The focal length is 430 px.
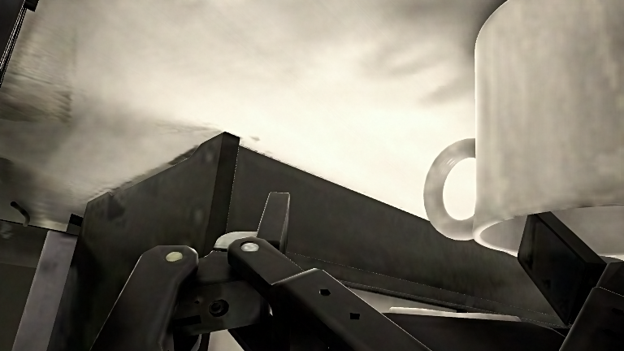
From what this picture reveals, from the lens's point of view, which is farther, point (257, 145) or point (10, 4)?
point (257, 145)

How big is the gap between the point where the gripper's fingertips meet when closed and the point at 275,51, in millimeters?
91

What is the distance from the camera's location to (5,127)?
0.304 meters

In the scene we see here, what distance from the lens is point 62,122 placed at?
28.9 cm

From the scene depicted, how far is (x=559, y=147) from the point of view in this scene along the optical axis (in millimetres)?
120

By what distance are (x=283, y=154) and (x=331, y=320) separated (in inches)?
9.19

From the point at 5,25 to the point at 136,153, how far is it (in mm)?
229

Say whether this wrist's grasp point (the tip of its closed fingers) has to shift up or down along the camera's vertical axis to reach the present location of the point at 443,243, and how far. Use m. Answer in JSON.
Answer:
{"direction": "down", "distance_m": 0.057}

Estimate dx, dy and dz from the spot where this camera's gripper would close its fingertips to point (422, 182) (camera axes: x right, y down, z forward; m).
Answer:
(0.052, -0.008, 0.168)

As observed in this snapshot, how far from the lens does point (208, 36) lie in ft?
0.625

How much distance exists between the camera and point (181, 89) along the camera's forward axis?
0.235 m

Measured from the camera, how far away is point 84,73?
0.228m

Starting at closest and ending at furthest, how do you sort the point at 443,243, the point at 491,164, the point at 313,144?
the point at 491,164
the point at 313,144
the point at 443,243

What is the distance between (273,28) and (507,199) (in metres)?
0.115

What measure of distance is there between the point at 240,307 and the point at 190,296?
0.044 feet

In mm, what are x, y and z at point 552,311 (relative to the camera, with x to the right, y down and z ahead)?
(343, 194, 612)

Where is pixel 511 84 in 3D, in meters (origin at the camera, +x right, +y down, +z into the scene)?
(0.065, -0.030, 0.139)

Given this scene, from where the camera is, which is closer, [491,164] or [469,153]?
[491,164]

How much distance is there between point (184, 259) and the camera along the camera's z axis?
105mm

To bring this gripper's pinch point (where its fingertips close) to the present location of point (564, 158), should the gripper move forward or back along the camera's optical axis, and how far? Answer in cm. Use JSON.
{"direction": "back", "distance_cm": 5.2}

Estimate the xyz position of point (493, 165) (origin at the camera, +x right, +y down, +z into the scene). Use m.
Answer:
(0.058, -0.003, 0.138)

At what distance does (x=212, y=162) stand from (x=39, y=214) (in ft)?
1.364

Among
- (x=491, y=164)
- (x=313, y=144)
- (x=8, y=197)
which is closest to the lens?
(x=491, y=164)

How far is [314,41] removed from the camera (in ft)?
0.616

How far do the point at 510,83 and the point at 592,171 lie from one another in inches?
1.59

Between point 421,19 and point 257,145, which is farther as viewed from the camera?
point 257,145

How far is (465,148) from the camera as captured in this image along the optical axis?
7.12 inches
